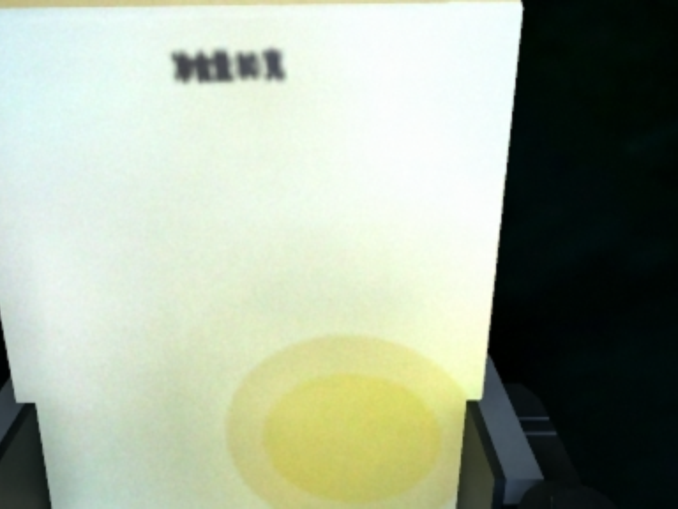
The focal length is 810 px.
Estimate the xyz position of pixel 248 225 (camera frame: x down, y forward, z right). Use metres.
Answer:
(-0.004, 0.112, -0.013)

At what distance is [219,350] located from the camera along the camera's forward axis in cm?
12.0

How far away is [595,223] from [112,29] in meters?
0.112

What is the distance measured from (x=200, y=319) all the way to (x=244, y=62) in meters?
0.038

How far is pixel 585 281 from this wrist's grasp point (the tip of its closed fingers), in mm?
78

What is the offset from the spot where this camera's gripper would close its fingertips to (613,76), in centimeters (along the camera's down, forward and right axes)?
(-6.1, 1.7, 6.8)

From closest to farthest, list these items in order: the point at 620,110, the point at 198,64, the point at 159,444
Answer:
the point at 198,64, the point at 159,444, the point at 620,110

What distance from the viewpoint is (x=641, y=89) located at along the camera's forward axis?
163 mm

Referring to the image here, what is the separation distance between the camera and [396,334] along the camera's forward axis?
0.394 feet

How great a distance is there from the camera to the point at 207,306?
0.117 m

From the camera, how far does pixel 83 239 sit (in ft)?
0.366

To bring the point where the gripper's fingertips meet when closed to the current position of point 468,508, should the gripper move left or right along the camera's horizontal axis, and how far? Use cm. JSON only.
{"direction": "right", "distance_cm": 3.4}

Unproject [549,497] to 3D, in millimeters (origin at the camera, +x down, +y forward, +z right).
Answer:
(30, 103, 26)

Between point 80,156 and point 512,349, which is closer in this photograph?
point 80,156

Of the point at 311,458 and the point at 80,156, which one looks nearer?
the point at 80,156

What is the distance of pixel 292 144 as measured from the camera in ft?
0.353

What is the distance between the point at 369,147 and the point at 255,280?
0.025 meters

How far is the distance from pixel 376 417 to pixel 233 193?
4.2 cm

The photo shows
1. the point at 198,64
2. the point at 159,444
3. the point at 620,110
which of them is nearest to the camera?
the point at 198,64

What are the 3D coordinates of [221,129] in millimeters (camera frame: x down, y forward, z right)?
(-16, 106, -16)

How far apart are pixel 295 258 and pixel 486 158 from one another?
0.030 metres

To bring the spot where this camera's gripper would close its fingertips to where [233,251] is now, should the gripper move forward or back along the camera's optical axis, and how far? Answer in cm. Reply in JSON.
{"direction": "back", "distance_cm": 3.1}

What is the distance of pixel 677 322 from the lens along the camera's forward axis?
0.183 m

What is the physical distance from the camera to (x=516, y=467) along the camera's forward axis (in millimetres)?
110

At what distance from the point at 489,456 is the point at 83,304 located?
0.061 m

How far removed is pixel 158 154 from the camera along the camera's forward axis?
0.107 meters

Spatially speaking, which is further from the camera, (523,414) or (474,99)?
(523,414)
